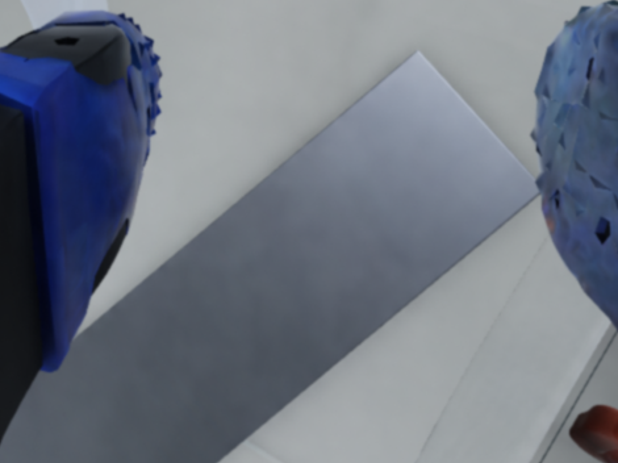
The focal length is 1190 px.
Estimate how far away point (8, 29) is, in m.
0.294
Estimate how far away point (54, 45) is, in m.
0.099
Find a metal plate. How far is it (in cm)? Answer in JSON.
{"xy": [250, 295], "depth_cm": 27.8}
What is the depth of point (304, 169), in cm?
28.0
